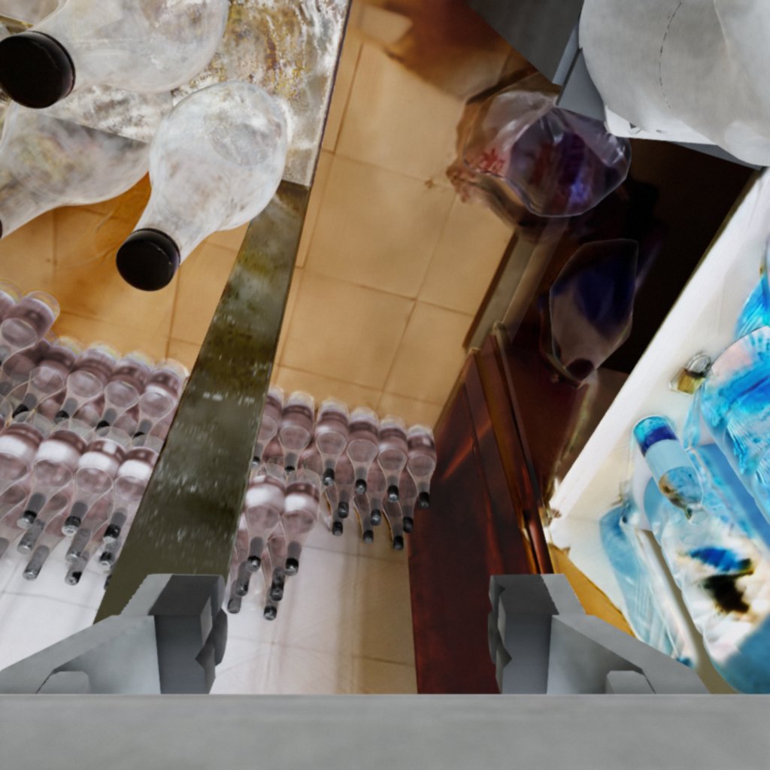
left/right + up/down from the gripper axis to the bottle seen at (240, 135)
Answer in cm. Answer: left 9.3 cm; up 14.0 cm
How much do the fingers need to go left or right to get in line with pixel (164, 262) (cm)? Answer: left 10.9 cm
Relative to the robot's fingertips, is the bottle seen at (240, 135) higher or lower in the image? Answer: higher
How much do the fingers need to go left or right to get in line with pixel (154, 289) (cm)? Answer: left 11.7 cm
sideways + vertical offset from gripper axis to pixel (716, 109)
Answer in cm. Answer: right 18.2 cm; up 13.9 cm
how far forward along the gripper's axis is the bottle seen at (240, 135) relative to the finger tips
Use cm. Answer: 35.1 cm
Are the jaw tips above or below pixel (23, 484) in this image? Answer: below
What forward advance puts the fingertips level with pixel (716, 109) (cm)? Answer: 24.9 cm
